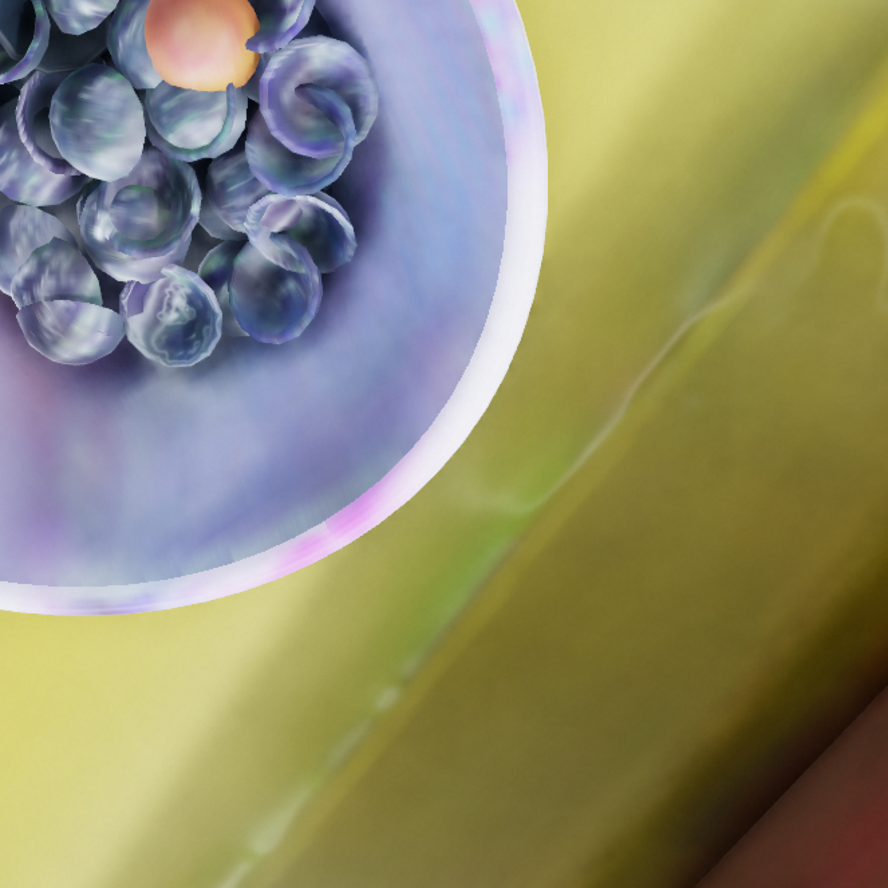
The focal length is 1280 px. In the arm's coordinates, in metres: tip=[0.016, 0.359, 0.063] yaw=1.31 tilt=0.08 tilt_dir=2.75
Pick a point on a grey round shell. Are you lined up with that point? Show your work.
Grey round shell: at (176, 326)
Going straight down, the gripper lands at: (515, 112)
Error right in the picture ~ -0.051 m
Error up in the picture ~ -0.039 m
Picture right, in the arm's axes = (cos(yaw), sin(yaw)) = (cos(1.31), sin(1.31)) = (0.258, 0.966)
Picture up, in the arm's axes = (-sin(yaw), cos(yaw)) = (-0.966, 0.258)
Move = error right * picture right + error up * picture up = -0.051 * (0.258, 0.966) + (-0.039) * (-0.966, 0.258) = (0.025, -0.059) m
Target = tip + move = (0.016, 0.359) + (0.025, -0.059) = (0.041, 0.300) m
Distance to move = sqrt(0.025**2 + (-0.059)**2) = 0.064 m
Lined up (within 0.02 m)? 0.064 >= 0.02, so no
